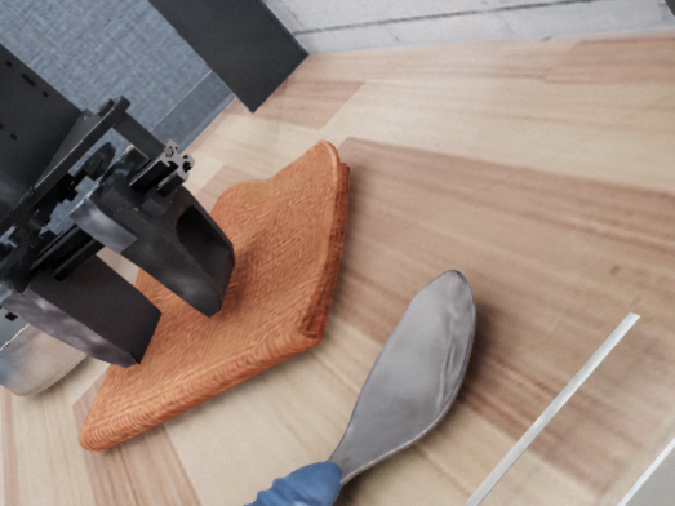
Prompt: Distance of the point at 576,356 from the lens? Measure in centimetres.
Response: About 15.5 centimetres from the camera.

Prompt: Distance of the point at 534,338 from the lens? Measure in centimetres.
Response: About 16.6 centimetres from the camera.

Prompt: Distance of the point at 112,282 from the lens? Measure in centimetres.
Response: About 27.2 centimetres from the camera.

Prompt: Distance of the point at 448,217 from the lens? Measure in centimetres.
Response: About 22.2 centimetres from the camera.

